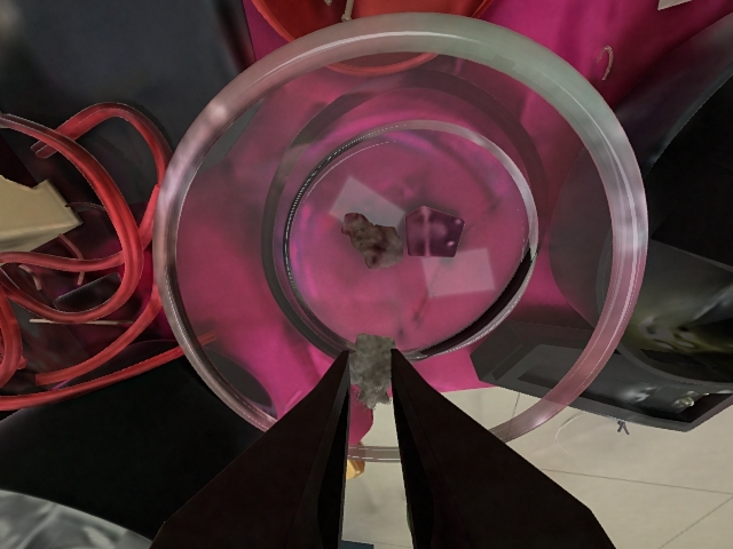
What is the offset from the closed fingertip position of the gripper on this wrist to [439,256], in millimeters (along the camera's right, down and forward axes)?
(37, -47, 23)

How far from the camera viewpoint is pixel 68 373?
0.145 meters

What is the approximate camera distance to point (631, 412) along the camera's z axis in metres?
0.142

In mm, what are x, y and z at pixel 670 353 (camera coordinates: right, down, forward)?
(156, 41, 129)

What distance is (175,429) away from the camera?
0.133 meters

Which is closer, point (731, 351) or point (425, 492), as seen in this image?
point (425, 492)

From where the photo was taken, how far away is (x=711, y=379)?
4.67 inches

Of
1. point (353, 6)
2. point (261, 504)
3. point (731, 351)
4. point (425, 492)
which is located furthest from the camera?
point (731, 351)

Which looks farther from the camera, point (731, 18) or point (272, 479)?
point (731, 18)

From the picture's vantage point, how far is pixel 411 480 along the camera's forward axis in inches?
3.07

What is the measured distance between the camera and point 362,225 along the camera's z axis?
12.5 cm

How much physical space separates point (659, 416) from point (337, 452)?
0.617 ft

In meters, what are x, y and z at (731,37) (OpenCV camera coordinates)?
(0.110, -0.072, 0.076)

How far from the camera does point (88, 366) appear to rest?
15.0 cm

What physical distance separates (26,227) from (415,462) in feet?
0.698

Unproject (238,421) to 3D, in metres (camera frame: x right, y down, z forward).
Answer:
(-0.083, 0.096, 0.163)

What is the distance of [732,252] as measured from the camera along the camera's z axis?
3.70 inches

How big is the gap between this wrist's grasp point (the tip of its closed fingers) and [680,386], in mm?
164

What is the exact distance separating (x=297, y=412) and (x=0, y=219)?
0.590ft

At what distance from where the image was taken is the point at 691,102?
75 mm

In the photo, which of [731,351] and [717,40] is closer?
[717,40]

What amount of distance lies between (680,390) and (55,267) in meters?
0.349

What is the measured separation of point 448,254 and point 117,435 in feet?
0.598

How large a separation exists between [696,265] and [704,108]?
0.075 m

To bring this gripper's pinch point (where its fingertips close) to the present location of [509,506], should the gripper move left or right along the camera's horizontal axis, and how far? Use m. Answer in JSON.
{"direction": "right", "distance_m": 0.019}

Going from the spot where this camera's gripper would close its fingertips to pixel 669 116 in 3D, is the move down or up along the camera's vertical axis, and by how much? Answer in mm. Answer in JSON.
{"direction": "up", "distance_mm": 88}

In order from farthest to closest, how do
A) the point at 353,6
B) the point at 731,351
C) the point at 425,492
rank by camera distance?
the point at 731,351
the point at 353,6
the point at 425,492
